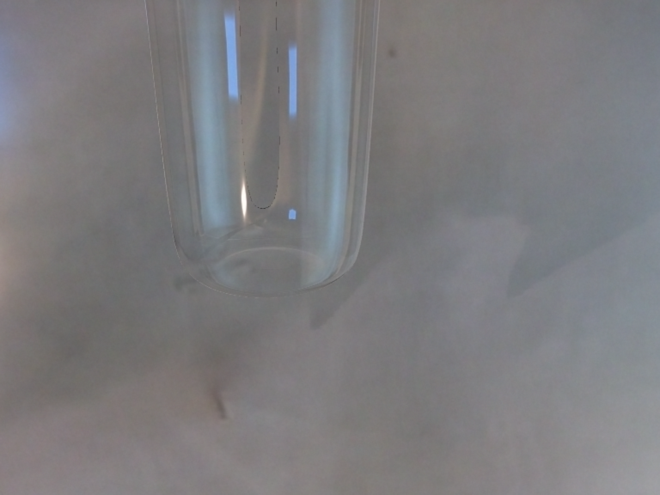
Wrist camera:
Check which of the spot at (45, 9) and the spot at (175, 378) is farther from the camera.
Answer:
the spot at (175, 378)
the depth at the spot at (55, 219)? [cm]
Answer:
18.1 cm
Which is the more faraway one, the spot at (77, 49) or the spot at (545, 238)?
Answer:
the spot at (545, 238)
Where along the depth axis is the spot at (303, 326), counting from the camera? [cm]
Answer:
21.5 cm
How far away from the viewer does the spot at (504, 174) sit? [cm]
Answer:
20.9 cm
